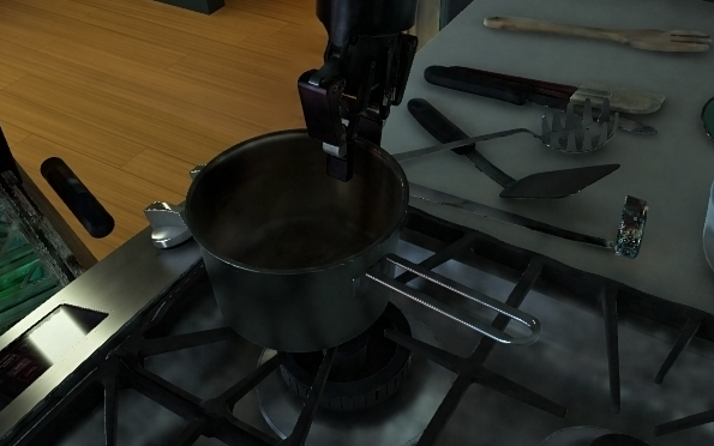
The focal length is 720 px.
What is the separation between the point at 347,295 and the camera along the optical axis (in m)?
0.517

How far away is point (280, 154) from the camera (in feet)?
2.014

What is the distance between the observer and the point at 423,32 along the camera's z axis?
141.5cm

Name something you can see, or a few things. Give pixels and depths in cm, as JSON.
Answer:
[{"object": "steel pot", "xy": [327, 282], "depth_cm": 49.7}, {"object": "pasta server", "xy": [565, 145], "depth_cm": 82.2}, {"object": "dark-handled utensil", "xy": [471, 83], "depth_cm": 90.4}, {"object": "black spatula", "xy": [568, 180], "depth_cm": 70.7}]

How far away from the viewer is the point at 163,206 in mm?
695

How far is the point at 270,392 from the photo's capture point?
2.006 ft

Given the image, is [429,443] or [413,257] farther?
[413,257]

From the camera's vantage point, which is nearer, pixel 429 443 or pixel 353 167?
pixel 429 443

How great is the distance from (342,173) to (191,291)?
169 mm

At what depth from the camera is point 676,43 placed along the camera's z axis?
96.7 centimetres

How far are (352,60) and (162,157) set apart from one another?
6.432 ft

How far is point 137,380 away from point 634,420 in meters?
0.404

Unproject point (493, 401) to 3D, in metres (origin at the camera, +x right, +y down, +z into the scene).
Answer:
(0.116, 0.152, 0.611)

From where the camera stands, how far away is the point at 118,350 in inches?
22.23

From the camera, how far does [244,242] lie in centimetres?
64.0

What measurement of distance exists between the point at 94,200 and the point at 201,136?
148.0 centimetres

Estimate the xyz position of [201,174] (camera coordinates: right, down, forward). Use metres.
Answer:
(-0.123, -0.038, 0.564)

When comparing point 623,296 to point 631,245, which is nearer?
point 623,296
